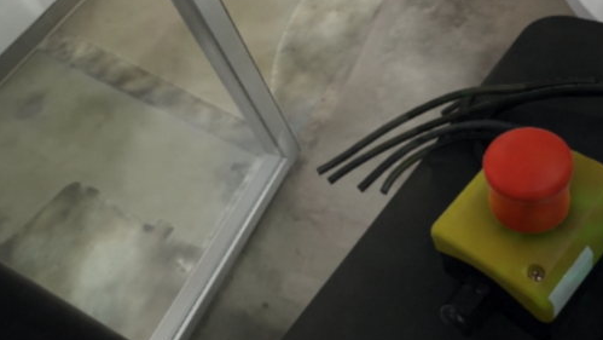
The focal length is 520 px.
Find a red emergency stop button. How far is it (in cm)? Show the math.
Position in the image: (516, 189)
Opposite edges: (528, 127), (528, 233)
Size in the image = 233 - 127 = 106 px
Physical size ≈ 5.0 cm
Depth = focal length × physical size / size in the image = 520 × 5.0 / 106 = 24.5 cm
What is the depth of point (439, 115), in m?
1.487
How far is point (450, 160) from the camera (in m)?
0.359
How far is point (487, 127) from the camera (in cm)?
34.5
